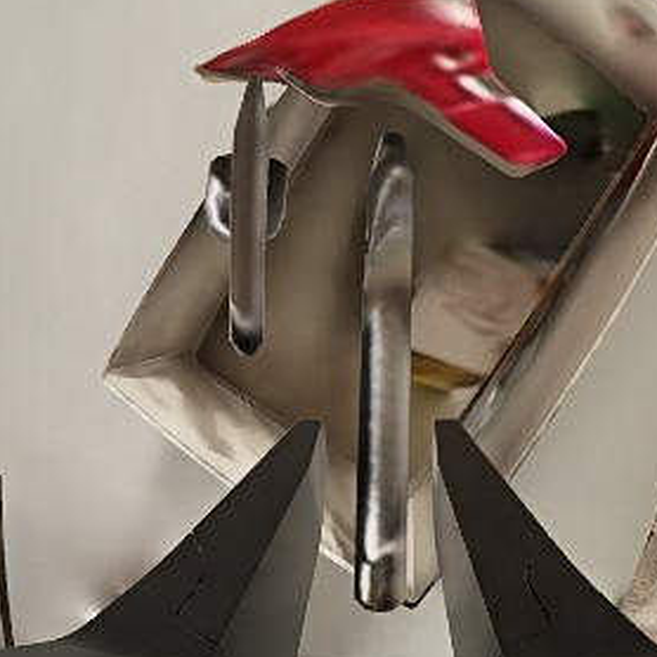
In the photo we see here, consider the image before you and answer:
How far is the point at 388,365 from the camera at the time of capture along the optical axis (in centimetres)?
10.9

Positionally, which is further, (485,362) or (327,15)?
(485,362)

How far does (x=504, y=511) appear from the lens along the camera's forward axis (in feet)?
0.230

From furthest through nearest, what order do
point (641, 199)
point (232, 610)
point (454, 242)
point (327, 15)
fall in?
point (454, 242) → point (641, 199) → point (327, 15) → point (232, 610)

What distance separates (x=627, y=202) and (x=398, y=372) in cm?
7.0

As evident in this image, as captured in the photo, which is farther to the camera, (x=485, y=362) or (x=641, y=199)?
(x=485, y=362)

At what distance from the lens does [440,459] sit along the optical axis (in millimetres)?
84

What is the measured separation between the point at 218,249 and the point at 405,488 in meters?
0.069

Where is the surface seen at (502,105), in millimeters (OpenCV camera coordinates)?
(28, -37, 86)

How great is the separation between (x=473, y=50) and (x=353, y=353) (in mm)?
81

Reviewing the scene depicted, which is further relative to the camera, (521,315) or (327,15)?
(521,315)

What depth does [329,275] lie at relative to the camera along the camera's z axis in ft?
0.465

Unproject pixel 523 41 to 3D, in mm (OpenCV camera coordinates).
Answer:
(46, -70, 122)

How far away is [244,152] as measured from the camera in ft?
0.298

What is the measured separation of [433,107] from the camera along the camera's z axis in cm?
8.8

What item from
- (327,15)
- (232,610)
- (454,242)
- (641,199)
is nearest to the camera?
(232,610)

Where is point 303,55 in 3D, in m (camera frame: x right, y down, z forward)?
(-0.005, -0.046, 0.091)

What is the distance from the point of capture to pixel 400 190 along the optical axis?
11.9cm

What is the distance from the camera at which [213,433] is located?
0.420 feet

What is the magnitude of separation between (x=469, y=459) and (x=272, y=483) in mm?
29

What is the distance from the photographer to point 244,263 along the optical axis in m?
0.097

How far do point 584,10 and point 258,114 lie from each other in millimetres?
80

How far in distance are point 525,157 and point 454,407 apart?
76 mm
